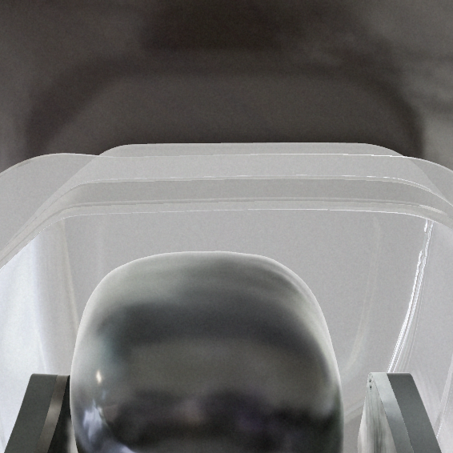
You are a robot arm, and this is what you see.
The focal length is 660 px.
Operator: If you want to line up with the surface at (277, 117), is it a left or a right move?
Robot: right
Operator: Tool frame: the surface at (277, 117)'s up/down offset from the tool axis? [m] Roughly is fine. Just the number. Use signs: + is up.
Robot: +0.05
Operator: How far ahead of the fingertips, along the gripper's axis, is the surface at (71, 101)? [m] Roughly is fine. Just the number.
Robot: 0.02
